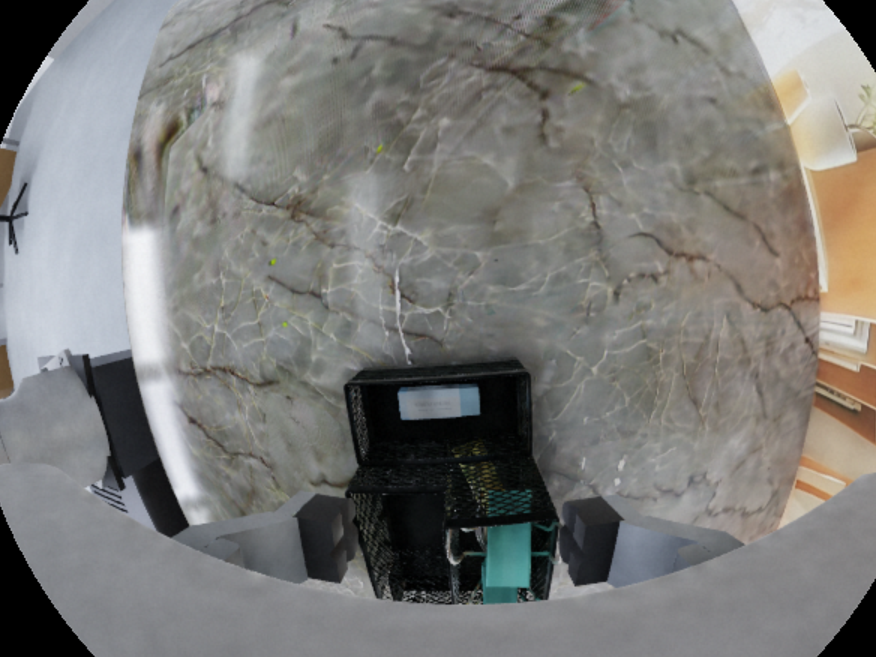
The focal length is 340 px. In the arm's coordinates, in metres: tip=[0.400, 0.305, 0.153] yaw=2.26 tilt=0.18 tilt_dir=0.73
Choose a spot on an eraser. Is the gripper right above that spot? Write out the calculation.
Eraser: pixel (447, 395)
Where the gripper would land: (458, 389)
Offset right in the picture ≈ -0.006 m
Offset up in the picture ≈ -0.004 m
Picture right, in the arm's axes = (cos(yaw), sin(yaw)) = (cos(2.26), sin(2.26)) = (-0.636, 0.772)
Picture up, in the arm's axes = (-sin(yaw), cos(yaw)) = (-0.772, -0.636)
Move = offset right × picture right + offset up × picture up = -0.006 × (-0.636, 0.772) + (-0.004) × (-0.772, -0.636) = (0.007, -0.002) m
Goal = tip + move = (0.400, 0.305) + (0.007, -0.002) = (0.407, 0.303) m
Length of the move = √(0.007² + (-0.002)²) = 0.007 m
Lined up (within 0.02 m)? 0.007 < 0.02, so yes
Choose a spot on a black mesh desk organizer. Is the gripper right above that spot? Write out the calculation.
Black mesh desk organizer: pixel (423, 503)
Where the gripper would land: (458, 389)
Offset right in the picture ≈ -0.024 m
Offset up in the picture ≈ -0.094 m
Picture right, in the arm's axes = (cos(yaw), sin(yaw)) = (cos(2.26), sin(2.26)) = (-0.636, 0.772)
Picture up, in the arm's axes = (-sin(yaw), cos(yaw)) = (-0.772, -0.636)
Move = offset right × picture right + offset up × picture up = -0.024 × (-0.636, 0.772) + (-0.094) × (-0.772, -0.636) = (0.088, 0.041) m
Goal = tip + move = (0.400, 0.305) + (0.088, 0.041) = (0.488, 0.346) m
Length of the move = √(0.088² + 0.041²) = 0.097 m
Lined up (within 0.02 m)? 0.097 ≥ 0.02, so no
